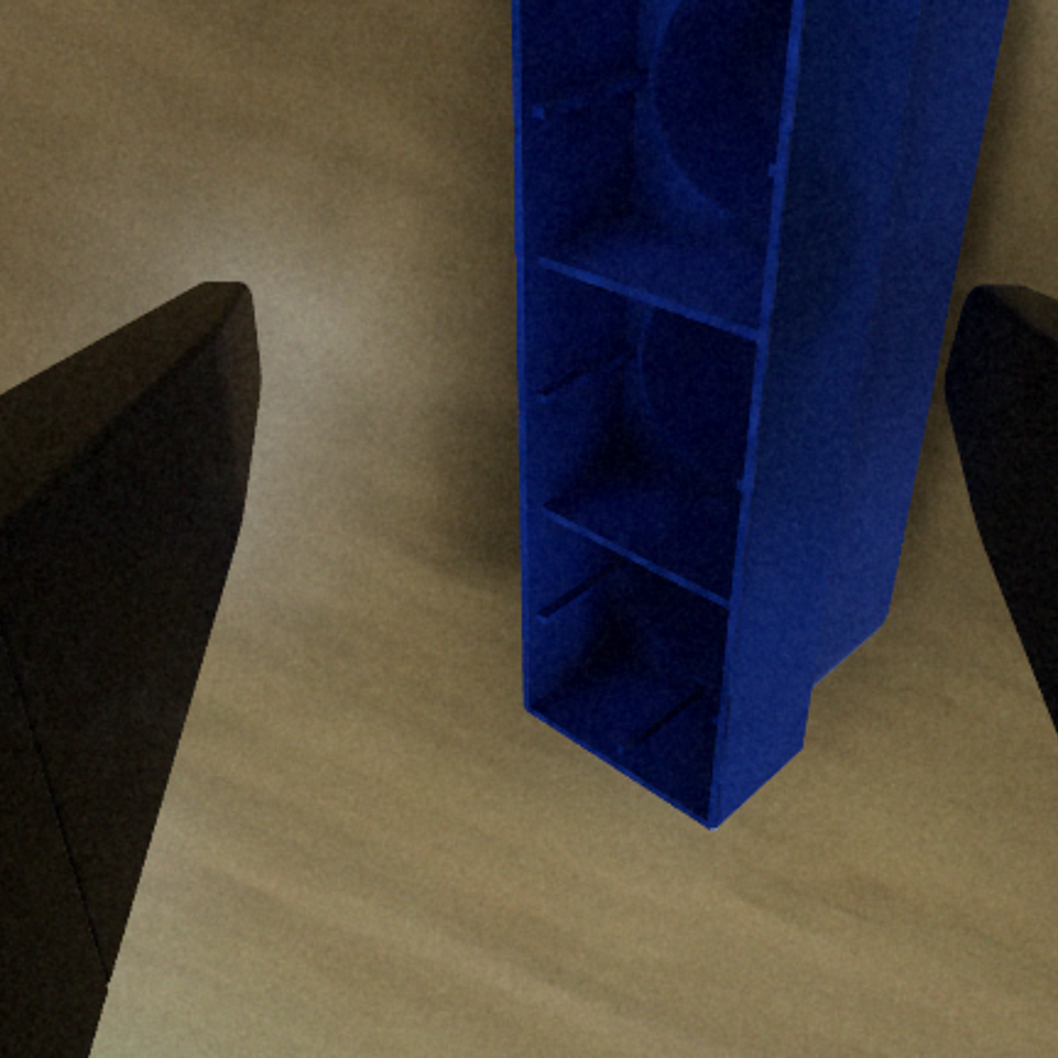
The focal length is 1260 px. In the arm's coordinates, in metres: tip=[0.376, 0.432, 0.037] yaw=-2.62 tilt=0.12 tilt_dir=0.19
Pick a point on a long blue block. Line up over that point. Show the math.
Long blue block: at (713, 224)
Spot straight below the gripper: (613, 206)
Offset right in the image ≈ 0.010 m
Offset up in the image ≈ 0.000 m
Image right, in the arm's axes = (cos(yaw), sin(yaw)) = (cos(-2.62), sin(-2.62)) = (-0.867, -0.498)
Image up, in the arm's axes = (-sin(yaw), cos(yaw)) = (0.498, -0.867)
Move = offset right × image right + offset up × image up = 0.010 × (-0.867, -0.498) + 0.000 × (0.498, -0.867) = (-0.009, -0.005) m
Target = tip + move = (0.376, 0.432) + (-0.009, -0.005) = (0.367, 0.427) m
Length of the move = √((-0.009)² + (-0.005)²) = 0.010 m
Lined up to begin with (within 0.02 m)? 0.010 < 0.02, so yes
